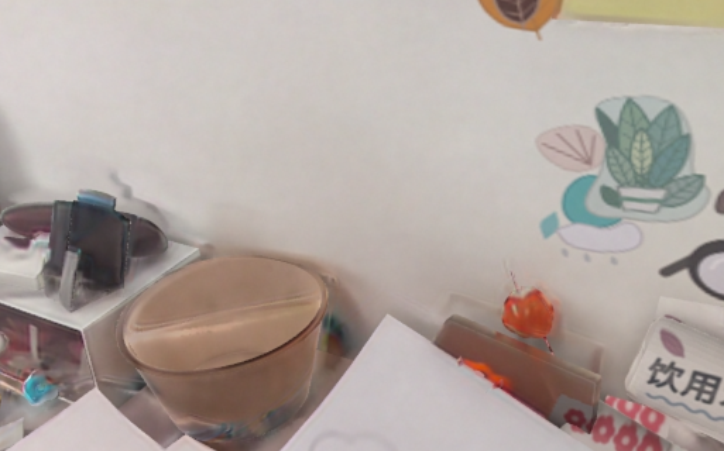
Is the tan container at [220, 377] nearer to the point the photo was taken from than the small white box at [11, 257]? Answer in JSON.
Answer:
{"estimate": true}
From where this photo was taken, how far away is the black phone stand at [74, 241], in centimetres? Answer in JSON.
Answer:
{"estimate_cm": 66.4}
How far from the camera would you say pixel [117, 319] is, in centimetres? Answer in JSON.
Answer:
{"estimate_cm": 66.3}
Depth estimate for pixel [522, 330], please. In centimetres, please. Answer in JSON.
Answer:
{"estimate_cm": 57.4}
How far away does pixel [0, 234] sit from the point where this was shot, in centimetres? Answer in JSON.
Answer:
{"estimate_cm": 78.2}
Which object lies further away from the lens, pixel [263, 279] or pixel [505, 402]? Answer in JSON.
Answer:
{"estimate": "pixel [263, 279]"}
How far away from the viewer does pixel [186, 427] sit, in centimetres? Answer in JSON.
Answer:
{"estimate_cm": 63.6}
What's the spatial distance between the black phone stand at [74, 241] and the small white box at [11, 257], in centimetres? Answer in JSON.
Answer:
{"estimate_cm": 8.7}
